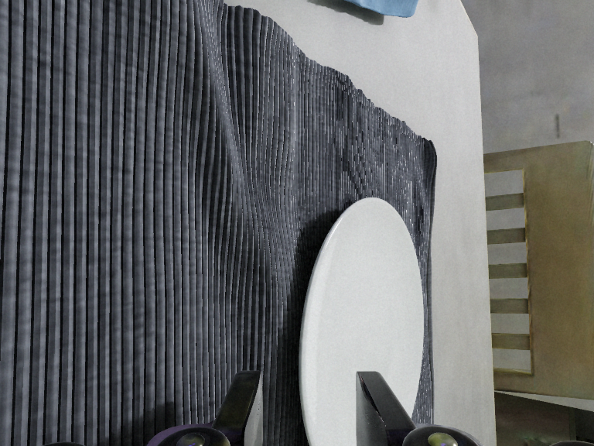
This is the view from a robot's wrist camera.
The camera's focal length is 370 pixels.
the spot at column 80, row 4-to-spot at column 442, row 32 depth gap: 30.3 centimeters
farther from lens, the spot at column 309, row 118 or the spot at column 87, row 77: the spot at column 309, row 118
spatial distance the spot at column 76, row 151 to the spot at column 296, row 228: 8.8 centimeters
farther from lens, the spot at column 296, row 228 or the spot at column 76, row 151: the spot at column 296, row 228
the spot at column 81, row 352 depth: 8.4 centimeters
